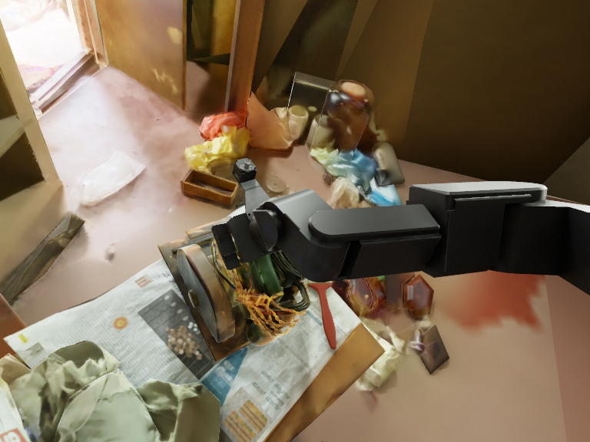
Prompt: Is the point at column 120, row 354 further away from the camera than the small box near column 207, row 181? Yes or no?
Response: No

Prompt: In the actual world, the orange-brown cardboard near column 260, row 122 is how far from the small box near column 207, row 181?
Response: 52 cm

Prompt: Kindly provide the distance between the transparent brown container near column 359, row 102 and the reddish-brown hexagon near column 420, row 291.
Response: 101 cm

Prompt: Do you think the point at column 293, row 144 or the transparent brown container near column 359, row 102 is closer to the camera?
Response: The transparent brown container near column 359, row 102

